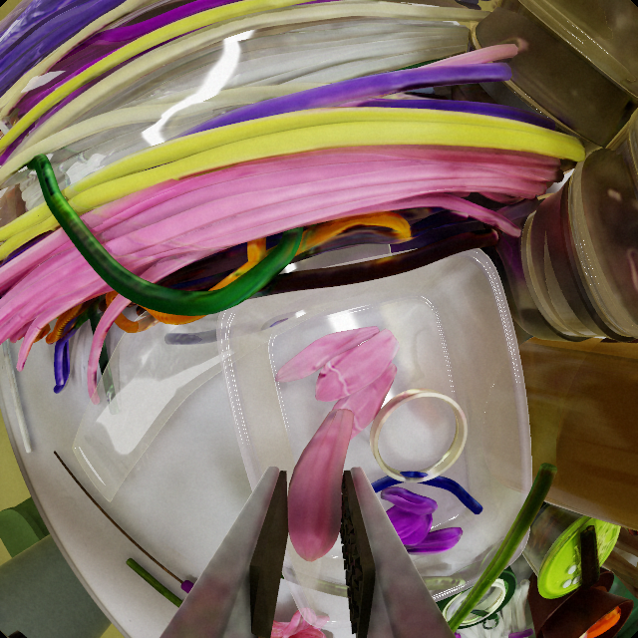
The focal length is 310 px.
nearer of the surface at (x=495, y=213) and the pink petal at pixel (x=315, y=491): pink petal at pixel (x=315, y=491)
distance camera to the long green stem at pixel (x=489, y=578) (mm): 91
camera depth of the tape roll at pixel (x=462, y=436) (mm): 147
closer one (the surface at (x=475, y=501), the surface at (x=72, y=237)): surface at (x=72, y=237)
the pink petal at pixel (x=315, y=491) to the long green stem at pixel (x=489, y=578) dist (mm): 106
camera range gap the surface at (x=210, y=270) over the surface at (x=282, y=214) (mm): 42
